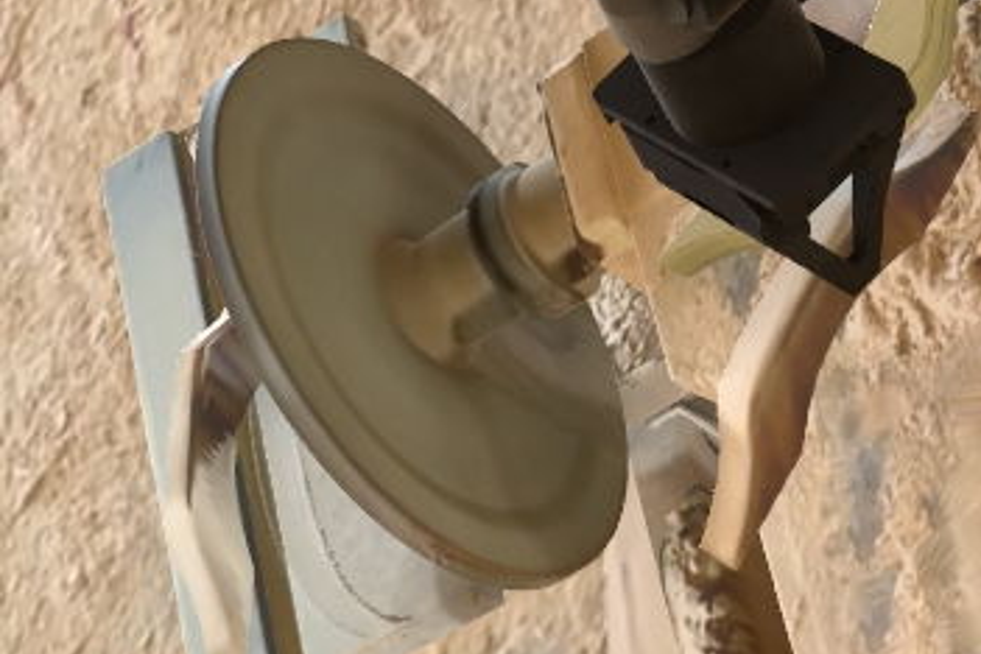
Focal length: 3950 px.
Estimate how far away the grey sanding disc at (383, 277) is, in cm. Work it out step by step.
True size ~ 25.7 cm
Edge pixels: (245, 58), (572, 575)
Size in the image = sqrt((572 - 245)**2 + (575 - 58)**2) = 612 px
Depth = focal length * true size / size in the image = 3950 * 25.7 / 612 = 165.9 cm
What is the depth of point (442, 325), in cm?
166.0
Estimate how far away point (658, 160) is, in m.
1.36
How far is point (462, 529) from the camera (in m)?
1.61
